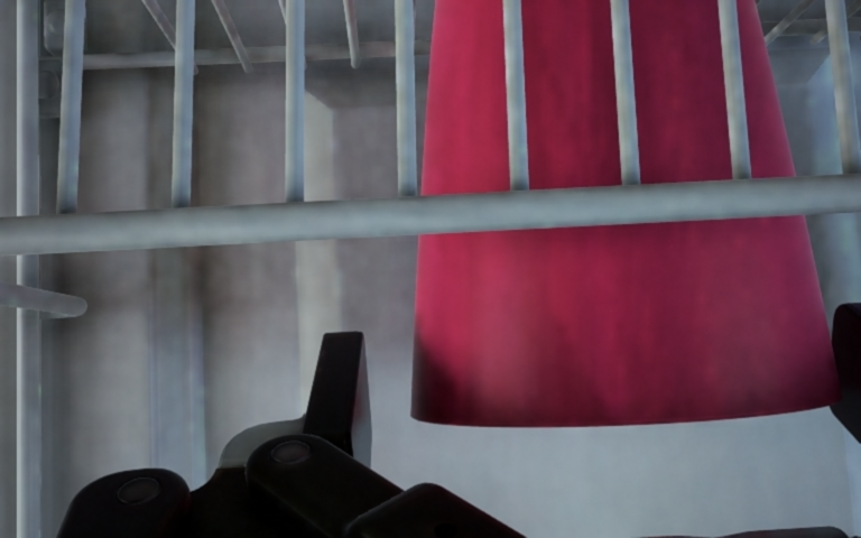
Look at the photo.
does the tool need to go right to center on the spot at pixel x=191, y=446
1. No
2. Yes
1
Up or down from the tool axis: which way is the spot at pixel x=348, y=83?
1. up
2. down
1
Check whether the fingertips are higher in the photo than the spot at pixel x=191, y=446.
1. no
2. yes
2
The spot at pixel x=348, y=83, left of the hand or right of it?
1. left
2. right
1
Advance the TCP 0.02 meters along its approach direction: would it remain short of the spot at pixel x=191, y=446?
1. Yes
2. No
1
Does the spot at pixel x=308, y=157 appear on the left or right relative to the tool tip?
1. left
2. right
1
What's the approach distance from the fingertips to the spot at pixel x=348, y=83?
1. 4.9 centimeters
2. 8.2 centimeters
2
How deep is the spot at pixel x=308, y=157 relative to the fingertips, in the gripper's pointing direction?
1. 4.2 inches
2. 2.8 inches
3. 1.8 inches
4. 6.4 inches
2
